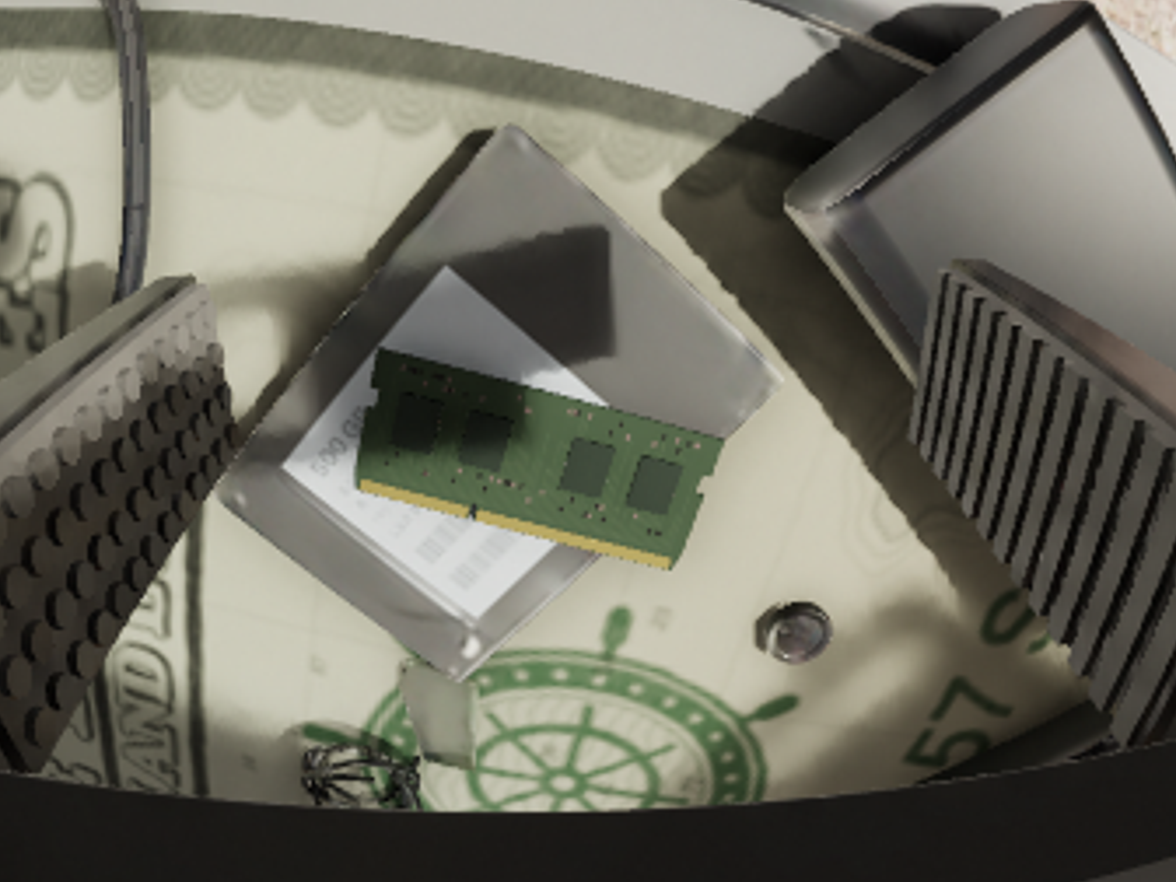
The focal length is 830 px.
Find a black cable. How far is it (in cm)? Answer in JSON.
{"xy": [138, 155], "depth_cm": 14.1}
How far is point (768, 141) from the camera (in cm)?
14.3
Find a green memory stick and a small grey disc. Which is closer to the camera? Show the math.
Green memory stick: pixel (600, 477), depth: about 15.8 cm
Small grey disc: pixel (803, 638), depth: about 18.4 cm
Compare the depths: 15.8 < 18.4
Answer: green memory stick
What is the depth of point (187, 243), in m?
0.154
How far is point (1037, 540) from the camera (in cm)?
6.6
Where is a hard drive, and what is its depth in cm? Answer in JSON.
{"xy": [593, 320], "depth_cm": 14.9}
